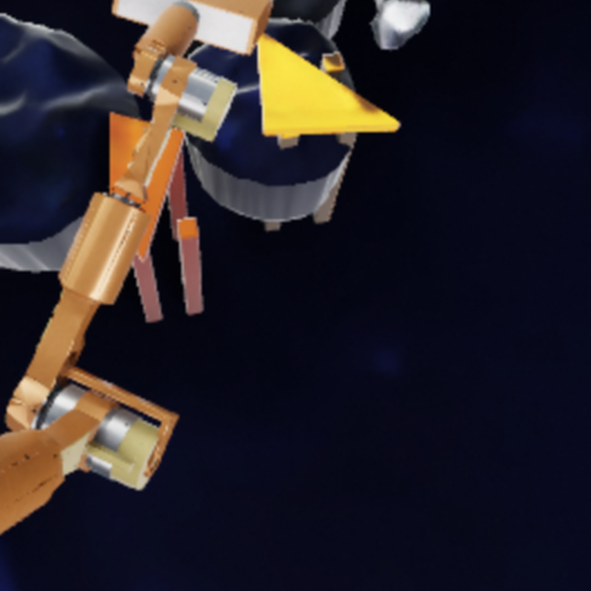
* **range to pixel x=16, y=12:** 2.24 m.
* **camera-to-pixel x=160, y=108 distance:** 1.13 m.
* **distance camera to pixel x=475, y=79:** 2.24 m.
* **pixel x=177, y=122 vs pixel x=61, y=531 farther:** Pixel x=61, y=531.
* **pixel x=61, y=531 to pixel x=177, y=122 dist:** 1.06 m.
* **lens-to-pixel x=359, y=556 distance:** 2.02 m.
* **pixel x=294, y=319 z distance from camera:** 2.12 m.
